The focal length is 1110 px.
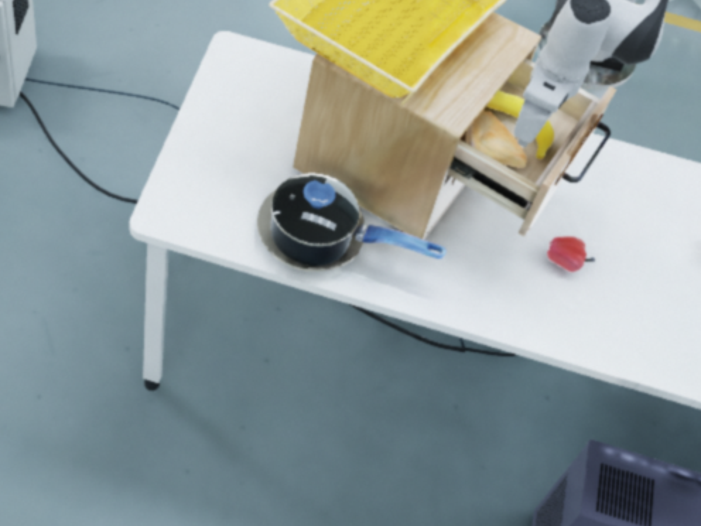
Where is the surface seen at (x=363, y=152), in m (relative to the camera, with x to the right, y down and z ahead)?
(0.026, -0.217, 2.167)

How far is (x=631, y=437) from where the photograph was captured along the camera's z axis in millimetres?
2978

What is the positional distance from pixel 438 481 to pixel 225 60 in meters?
1.163

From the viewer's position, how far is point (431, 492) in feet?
9.182

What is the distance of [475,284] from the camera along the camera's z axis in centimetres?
223.9

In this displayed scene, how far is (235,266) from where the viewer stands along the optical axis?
7.171 ft

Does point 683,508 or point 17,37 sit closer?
point 683,508

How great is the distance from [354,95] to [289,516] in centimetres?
112.3

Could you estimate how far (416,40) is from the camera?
211.0 centimetres

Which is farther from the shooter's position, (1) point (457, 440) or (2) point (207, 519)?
(1) point (457, 440)

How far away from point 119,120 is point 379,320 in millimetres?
991

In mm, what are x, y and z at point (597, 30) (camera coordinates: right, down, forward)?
(408, -386, 1859)

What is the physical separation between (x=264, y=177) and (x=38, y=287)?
0.933m

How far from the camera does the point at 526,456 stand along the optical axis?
289.7 centimetres

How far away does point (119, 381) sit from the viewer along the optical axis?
9.234 feet

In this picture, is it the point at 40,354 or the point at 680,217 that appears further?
the point at 40,354

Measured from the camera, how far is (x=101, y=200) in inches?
122.29
